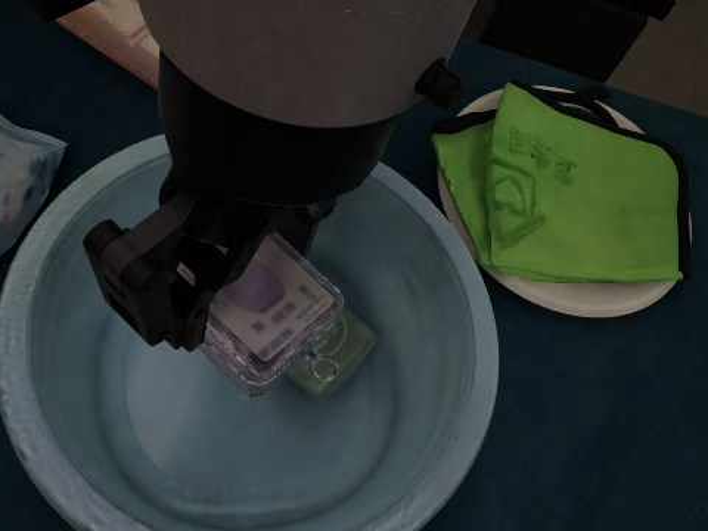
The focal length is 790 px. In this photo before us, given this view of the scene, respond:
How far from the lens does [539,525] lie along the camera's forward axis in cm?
48.3

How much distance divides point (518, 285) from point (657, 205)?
0.144 meters

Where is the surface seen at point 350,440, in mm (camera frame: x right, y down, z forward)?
(-2, 107, 480)

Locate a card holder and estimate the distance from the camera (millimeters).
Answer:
(279,335), 340 millimeters

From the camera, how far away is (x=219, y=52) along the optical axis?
18.5cm

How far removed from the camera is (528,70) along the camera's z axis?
667mm

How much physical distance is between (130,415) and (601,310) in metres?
0.318

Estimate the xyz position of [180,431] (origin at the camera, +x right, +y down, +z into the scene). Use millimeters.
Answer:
(-101, 97, 463)

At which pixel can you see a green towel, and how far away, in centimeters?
[536, 189], 57.2 centimeters

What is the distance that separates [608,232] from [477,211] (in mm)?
105

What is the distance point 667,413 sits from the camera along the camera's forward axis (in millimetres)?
538

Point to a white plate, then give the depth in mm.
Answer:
(615, 300), 551 mm

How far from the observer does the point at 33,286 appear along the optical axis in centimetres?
39.7

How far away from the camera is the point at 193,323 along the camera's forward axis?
1.047 feet

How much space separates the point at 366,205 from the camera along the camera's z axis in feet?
1.595

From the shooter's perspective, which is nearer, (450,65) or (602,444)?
(602,444)

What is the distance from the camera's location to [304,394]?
48.8cm

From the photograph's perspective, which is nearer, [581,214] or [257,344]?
[257,344]

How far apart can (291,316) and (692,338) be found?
1.181ft

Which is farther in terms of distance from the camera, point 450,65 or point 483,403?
point 450,65
